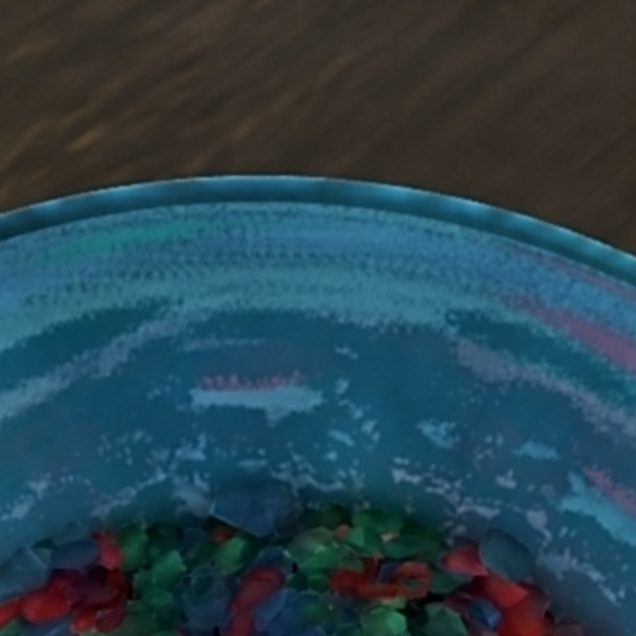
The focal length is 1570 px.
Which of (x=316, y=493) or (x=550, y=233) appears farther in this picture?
(x=316, y=493)

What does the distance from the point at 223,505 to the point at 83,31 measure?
0.320ft

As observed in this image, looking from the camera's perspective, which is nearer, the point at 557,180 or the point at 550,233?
the point at 550,233

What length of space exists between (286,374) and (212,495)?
2.7 cm

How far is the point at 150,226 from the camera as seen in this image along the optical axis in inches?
6.50

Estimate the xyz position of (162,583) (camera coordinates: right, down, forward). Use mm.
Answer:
(-20, 34, 203)

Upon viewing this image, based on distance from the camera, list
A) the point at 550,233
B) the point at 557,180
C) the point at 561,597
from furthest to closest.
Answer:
1. the point at 557,180
2. the point at 561,597
3. the point at 550,233

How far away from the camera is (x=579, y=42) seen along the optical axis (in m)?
0.270

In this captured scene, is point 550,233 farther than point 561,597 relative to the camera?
No

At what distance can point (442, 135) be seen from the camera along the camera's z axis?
264mm

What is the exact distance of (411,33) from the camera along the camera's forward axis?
26.7cm

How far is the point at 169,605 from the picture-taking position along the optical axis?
0.660 ft

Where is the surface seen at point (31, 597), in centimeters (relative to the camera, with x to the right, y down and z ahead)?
(-3.7, 3.6, 20.1)

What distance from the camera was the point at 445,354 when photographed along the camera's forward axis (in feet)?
0.582

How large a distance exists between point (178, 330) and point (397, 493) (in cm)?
4.0

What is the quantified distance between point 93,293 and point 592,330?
0.054 metres

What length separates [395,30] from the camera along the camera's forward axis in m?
0.267

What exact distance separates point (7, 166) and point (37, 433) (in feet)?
0.266

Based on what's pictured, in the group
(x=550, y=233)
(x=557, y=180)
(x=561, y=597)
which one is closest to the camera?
(x=550, y=233)

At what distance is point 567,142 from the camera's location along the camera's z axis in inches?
10.47

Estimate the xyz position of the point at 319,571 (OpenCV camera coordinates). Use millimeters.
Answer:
(0, 32, 202)

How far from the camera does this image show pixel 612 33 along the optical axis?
271 mm
